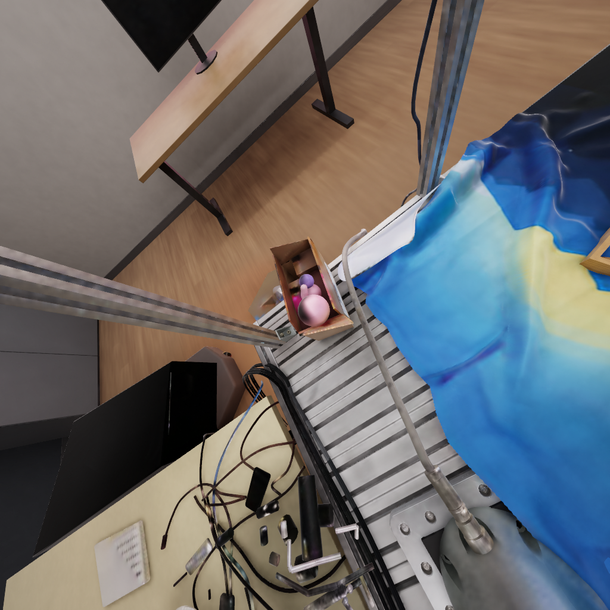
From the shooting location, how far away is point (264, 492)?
44.4 centimetres

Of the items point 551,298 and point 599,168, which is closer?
point 551,298

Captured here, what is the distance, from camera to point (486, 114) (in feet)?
4.107

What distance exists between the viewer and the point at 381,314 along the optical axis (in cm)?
42.4

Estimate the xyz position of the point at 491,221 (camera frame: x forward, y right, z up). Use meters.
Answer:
(0.400, 0.374, 0.168)

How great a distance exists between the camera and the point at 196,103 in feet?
4.066

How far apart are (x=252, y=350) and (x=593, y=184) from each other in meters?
1.491

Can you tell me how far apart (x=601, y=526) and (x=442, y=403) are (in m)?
0.196

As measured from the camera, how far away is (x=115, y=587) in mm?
515

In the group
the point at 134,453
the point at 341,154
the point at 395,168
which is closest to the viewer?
the point at 134,453

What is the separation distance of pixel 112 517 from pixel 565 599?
38.58 inches

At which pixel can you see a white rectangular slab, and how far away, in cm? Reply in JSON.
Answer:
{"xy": [124, 556], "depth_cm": 53.2}

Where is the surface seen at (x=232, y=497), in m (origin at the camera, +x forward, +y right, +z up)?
(0.475, -0.172, -0.457)

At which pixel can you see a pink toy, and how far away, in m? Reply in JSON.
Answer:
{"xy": [319, 307], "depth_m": 0.306}

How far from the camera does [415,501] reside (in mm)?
322

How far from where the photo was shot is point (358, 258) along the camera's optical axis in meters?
0.460

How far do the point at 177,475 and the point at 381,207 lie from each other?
1.641 metres

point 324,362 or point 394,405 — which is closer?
point 394,405

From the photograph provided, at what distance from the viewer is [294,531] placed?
37.5 centimetres
